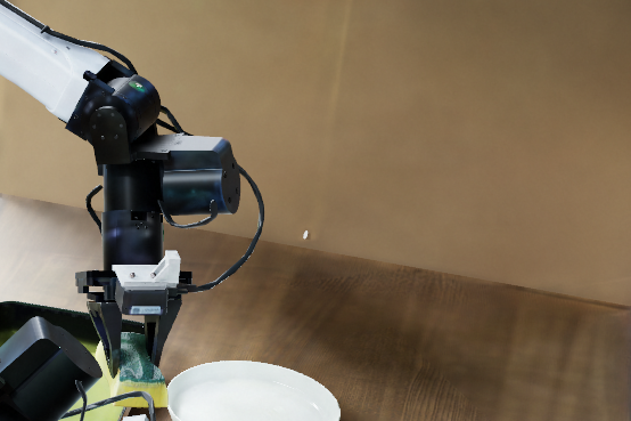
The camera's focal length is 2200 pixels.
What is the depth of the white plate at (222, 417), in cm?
231.5
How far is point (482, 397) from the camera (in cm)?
241.7
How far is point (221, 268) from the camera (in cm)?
263.5
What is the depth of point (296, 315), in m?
2.55
